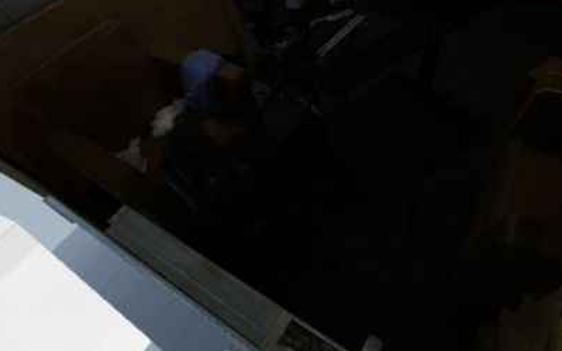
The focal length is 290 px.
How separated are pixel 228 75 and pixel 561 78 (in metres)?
1.340

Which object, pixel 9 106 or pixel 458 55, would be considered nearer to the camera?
pixel 9 106

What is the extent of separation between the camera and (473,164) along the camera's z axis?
1.602 m

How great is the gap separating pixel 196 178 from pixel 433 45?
1506mm

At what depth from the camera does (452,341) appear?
1.107 metres

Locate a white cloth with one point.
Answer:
[162, 116]

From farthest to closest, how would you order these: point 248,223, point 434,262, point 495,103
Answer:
point 495,103 → point 434,262 → point 248,223

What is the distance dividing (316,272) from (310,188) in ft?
1.691

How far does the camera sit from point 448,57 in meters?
2.217

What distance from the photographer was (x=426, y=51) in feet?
5.676

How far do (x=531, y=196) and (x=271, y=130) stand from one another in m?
1.590

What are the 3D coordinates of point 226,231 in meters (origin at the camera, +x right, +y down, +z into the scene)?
(-0.310, 0.344, 1.722)

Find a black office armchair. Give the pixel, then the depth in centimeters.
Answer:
(231,193), 91.6 centimeters

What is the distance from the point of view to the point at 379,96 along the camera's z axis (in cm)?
212.3

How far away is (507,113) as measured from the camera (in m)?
1.765

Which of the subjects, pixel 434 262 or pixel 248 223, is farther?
pixel 434 262

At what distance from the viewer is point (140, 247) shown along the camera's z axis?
41.73 inches

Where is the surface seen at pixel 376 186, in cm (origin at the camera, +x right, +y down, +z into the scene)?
(57.7, 7.6, 166.5)

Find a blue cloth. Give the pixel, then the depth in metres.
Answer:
[197, 75], 1.484 metres

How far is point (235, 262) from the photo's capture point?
1.584 m
